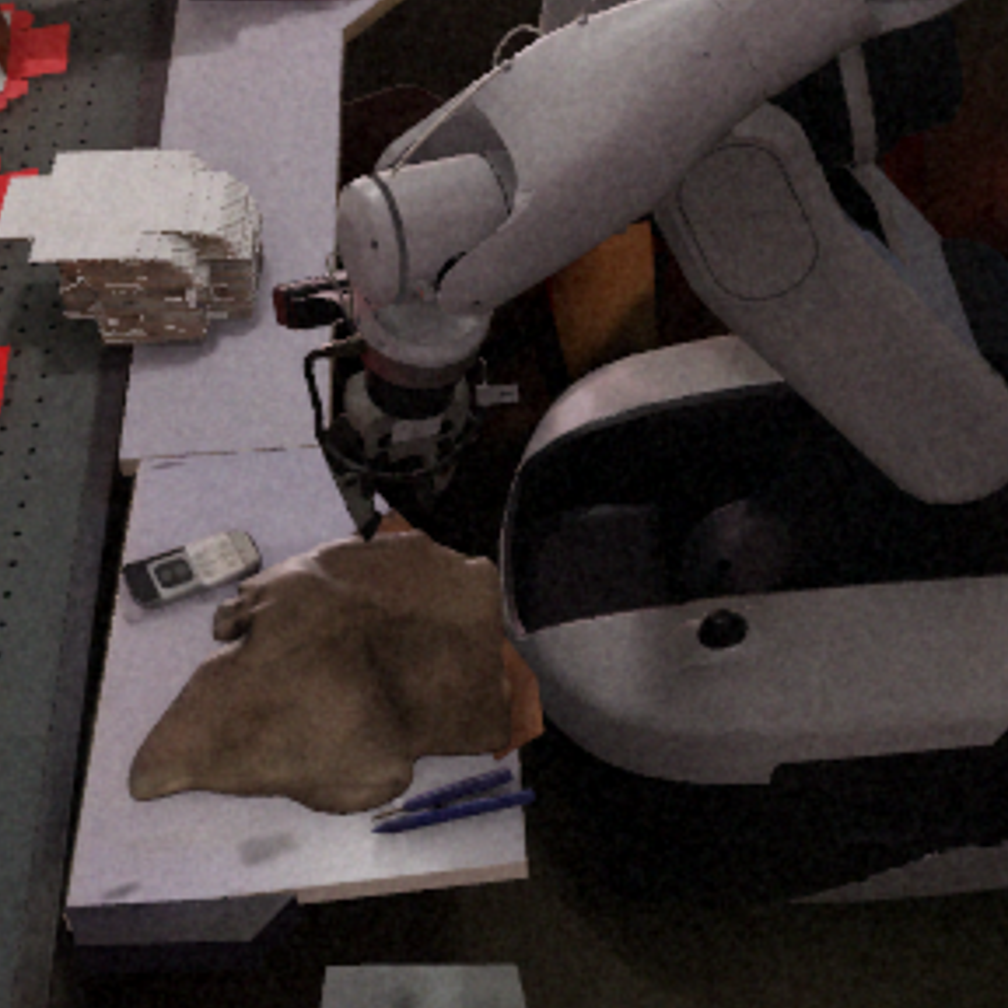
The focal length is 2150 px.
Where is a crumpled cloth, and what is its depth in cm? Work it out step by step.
Position in the image: (323, 631)
Edges: (192, 673), (506, 673)
Apparent span = 506 - 192 = 314 px
Actual span ≈ 21.4 cm
Depth = focal length × actual span / apparent span = 2150 × 21.4 / 314 = 146.5 cm
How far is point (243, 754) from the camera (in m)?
1.407
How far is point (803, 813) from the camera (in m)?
2.044
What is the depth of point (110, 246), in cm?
166.2
